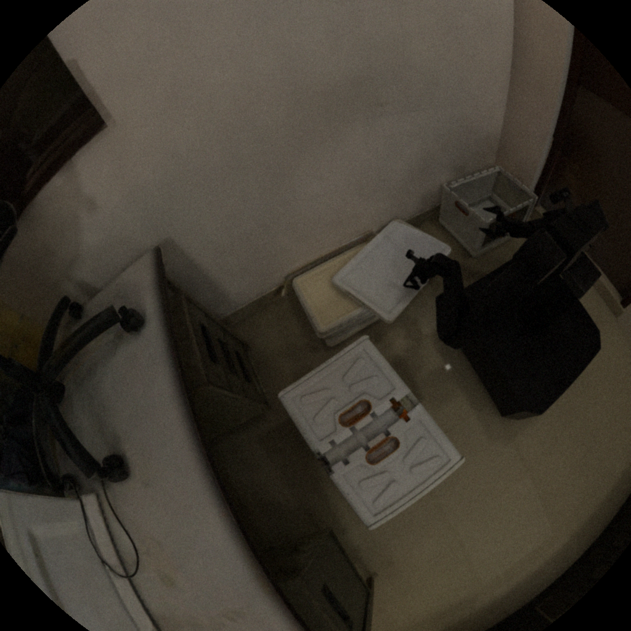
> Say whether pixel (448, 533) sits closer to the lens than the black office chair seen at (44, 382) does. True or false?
false
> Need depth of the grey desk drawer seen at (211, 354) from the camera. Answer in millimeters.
Estimated at 840 mm.
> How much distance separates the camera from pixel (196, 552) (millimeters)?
Pixel (196, 552) sits about 343 mm away.
